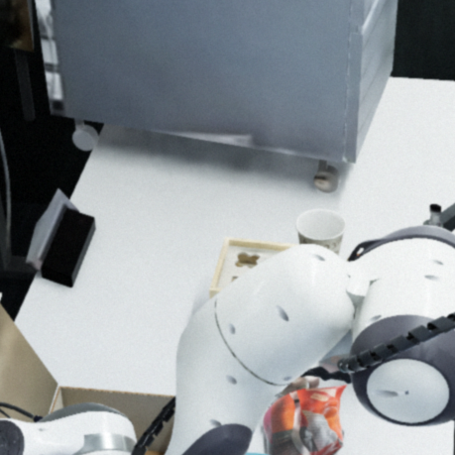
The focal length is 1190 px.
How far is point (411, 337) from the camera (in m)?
0.933
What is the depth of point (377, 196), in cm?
231.9
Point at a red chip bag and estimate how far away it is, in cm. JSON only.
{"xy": [302, 434], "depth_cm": 176.1}
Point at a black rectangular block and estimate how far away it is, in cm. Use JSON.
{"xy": [53, 235], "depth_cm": 221.2}
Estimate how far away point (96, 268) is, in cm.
218.1
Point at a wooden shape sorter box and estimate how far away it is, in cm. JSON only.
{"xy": [218, 269], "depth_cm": 194.2}
